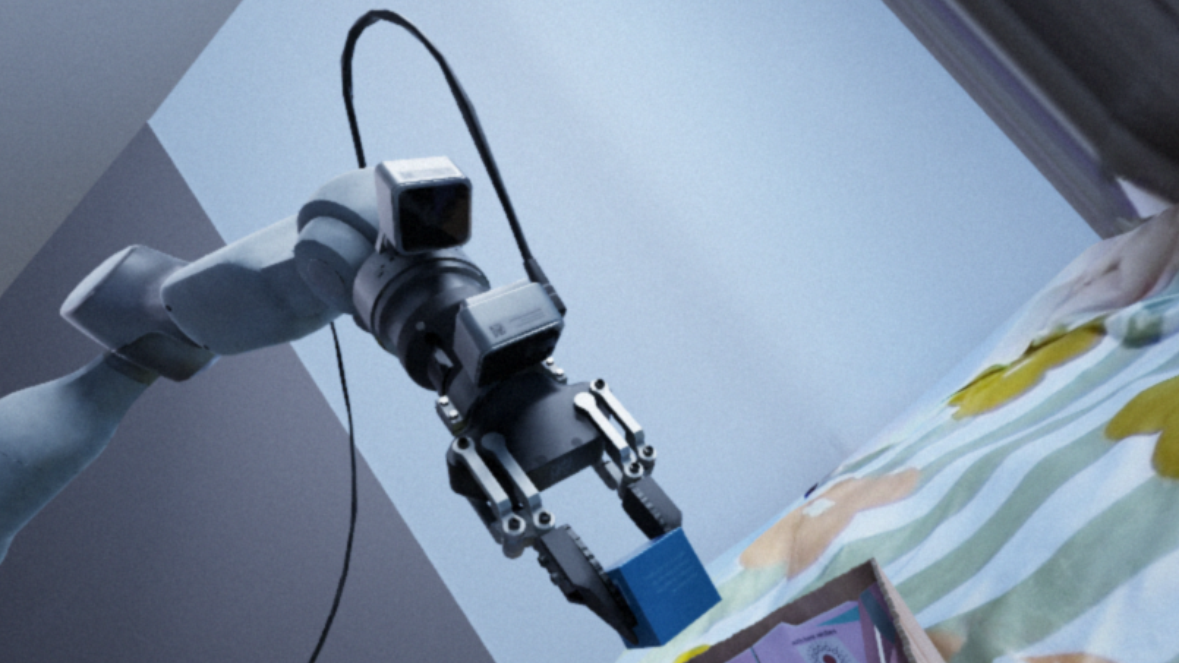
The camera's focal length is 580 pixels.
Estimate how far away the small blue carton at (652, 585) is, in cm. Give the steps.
Physical size ~ 3.9 cm
Opposite edges: (632, 551), (679, 632)
Size in pixels = sqrt((679 - 632)**2 + (632 - 551)**2) = 94 px
Depth = focal length * physical size / size in pixels = 580 * 3.9 / 94 = 24.1 cm
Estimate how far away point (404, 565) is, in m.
1.755
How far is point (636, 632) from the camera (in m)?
0.250
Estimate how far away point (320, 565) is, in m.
1.831
